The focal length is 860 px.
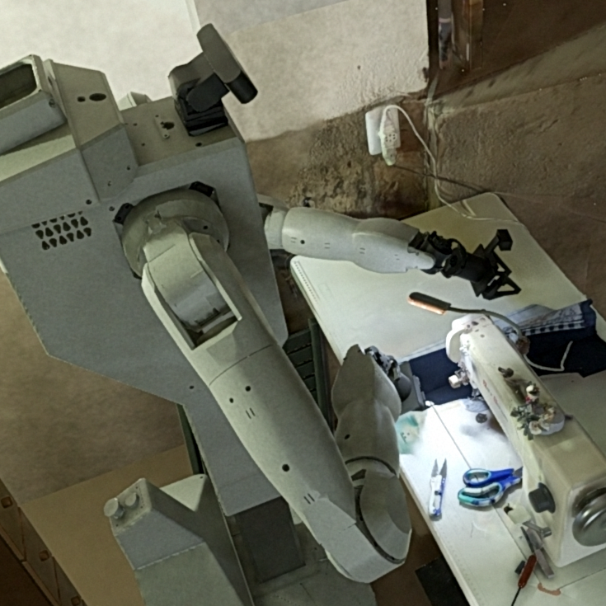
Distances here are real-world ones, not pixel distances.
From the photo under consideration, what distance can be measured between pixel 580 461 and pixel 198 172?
2.406 feet

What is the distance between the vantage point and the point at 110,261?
1.304 metres

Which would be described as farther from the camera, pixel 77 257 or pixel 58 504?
pixel 58 504

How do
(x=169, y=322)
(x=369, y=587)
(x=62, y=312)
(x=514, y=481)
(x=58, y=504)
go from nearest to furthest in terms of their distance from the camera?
(x=169, y=322)
(x=62, y=312)
(x=514, y=481)
(x=369, y=587)
(x=58, y=504)

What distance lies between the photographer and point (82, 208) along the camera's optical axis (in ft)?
3.885

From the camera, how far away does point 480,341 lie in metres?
1.538

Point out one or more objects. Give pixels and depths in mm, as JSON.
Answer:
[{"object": "white plug adapter", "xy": [388, 142], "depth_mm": 2030}, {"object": "blue handled scissors", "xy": [476, 492], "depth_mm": 1553}]

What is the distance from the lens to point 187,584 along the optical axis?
6.236ft

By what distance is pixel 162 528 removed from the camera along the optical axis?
1839mm

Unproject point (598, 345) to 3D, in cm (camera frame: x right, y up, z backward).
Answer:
(62.2, -8.8, -177.5)

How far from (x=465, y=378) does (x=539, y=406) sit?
0.679 feet

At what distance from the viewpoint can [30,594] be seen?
1.784 meters

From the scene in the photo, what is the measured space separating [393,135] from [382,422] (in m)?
0.901

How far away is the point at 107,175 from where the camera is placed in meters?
1.183

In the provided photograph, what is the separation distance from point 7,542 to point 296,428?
2.744 feet

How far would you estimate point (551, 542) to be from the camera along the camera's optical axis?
1.433 meters

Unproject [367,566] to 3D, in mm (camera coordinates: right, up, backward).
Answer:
(86, -351, -1134)

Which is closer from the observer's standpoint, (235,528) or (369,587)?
(369,587)
